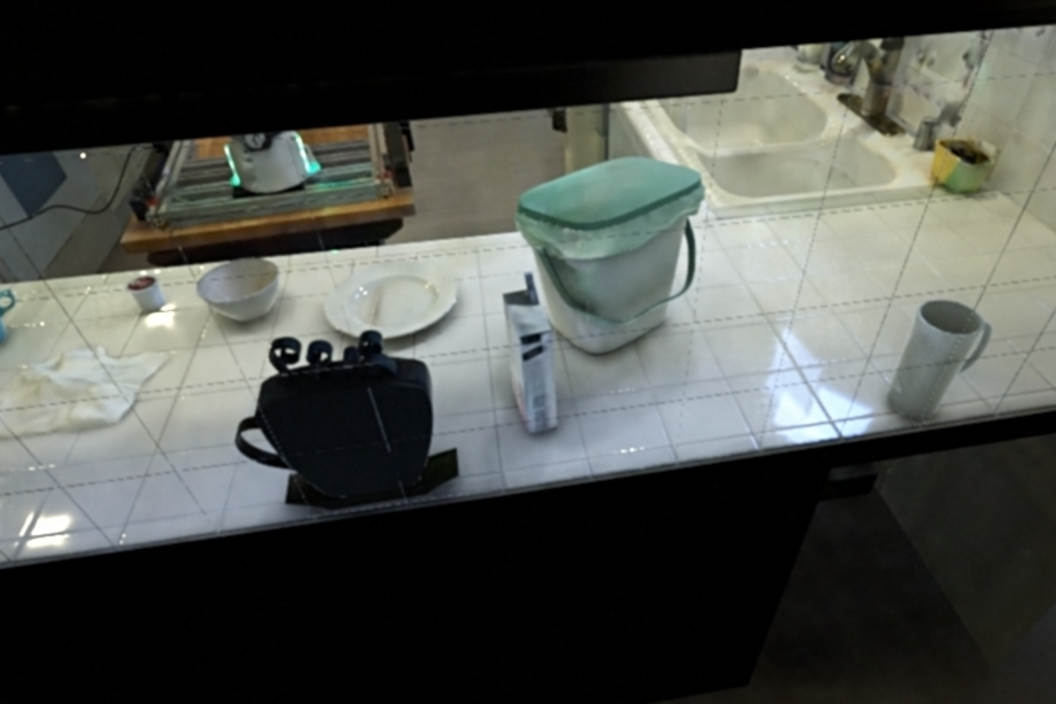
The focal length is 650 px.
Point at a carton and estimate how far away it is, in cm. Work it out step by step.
Location: (527, 309)
Endpoints: (524, 289), (540, 431)
Size in pixels = √((540 − 524)² + (431 − 289)²) = 143 px
True size ≈ 18.8 cm
Depth = focal length × true size / size in pixels = 650 × 18.8 / 143 = 85.5 cm
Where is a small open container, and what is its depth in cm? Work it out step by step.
Location: (953, 176)
Endpoints: (935, 150), (982, 181)
Size in pixels = √((982 − 935)² + (181 − 150)²) = 56 px
True size ≈ 11.7 cm
Depth = focal length × true size / size in pixels = 650 × 11.7 / 56 = 135.8 cm
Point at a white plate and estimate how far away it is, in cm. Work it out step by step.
Location: (410, 297)
Endpoints: (325, 299), (455, 299)
Size in pixels = 455 − 325 = 130 px
True size ≈ 21.2 cm
Depth = focal length × true size / size in pixels = 650 × 21.2 / 130 = 106.0 cm
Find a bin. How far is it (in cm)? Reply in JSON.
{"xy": [627, 290], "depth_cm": 93.1}
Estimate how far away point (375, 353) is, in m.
0.661
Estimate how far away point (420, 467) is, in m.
0.761
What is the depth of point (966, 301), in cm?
107.6
